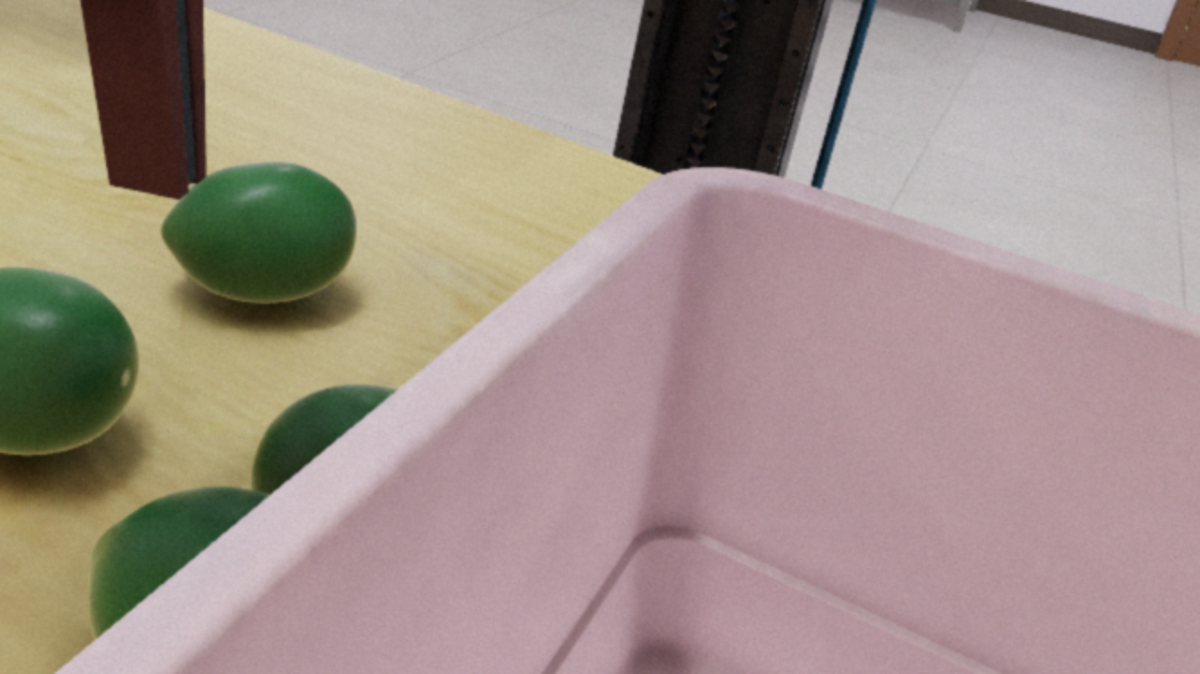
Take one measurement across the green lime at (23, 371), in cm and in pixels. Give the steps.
Real size ≈ 5.6 cm
Endpoints: (23, 268), (23, 454)
Size in pixels = 454 − 268 = 186 px
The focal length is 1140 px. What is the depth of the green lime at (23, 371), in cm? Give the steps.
Distance = focal length × real size ÷ size in pixels = 1140 × 5.6 ÷ 186 = 34.3 cm
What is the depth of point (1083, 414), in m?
0.254
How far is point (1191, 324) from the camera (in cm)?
24.2
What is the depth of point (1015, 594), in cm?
26.9
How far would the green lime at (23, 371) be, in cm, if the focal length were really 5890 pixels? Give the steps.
Distance = focal length × real size ÷ size in pixels = 5890 × 5.6 ÷ 186 = 177.3 cm
